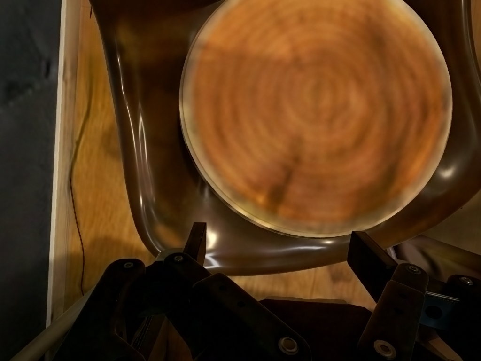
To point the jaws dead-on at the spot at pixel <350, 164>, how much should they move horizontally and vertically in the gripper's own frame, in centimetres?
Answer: To line the gripper up with the spot at pixel <350, 164> in its own frame, it should move 11.0 cm right and 1.4 cm up.
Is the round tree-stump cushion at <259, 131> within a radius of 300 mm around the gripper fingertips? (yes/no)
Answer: Yes.
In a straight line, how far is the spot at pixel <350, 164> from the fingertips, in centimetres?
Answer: Around 18.5 cm, I'd say.
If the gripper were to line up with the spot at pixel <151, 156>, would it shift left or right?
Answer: For the spot at pixel <151, 156>, it's left.
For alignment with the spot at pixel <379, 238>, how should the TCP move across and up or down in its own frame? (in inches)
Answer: The gripper should go 7.7 in right and 4.5 in down.
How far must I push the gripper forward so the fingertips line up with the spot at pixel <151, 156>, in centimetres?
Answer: 21.2 cm more.
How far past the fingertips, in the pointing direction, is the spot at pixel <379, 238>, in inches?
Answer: Roughly 8.3 in ahead of the tips.
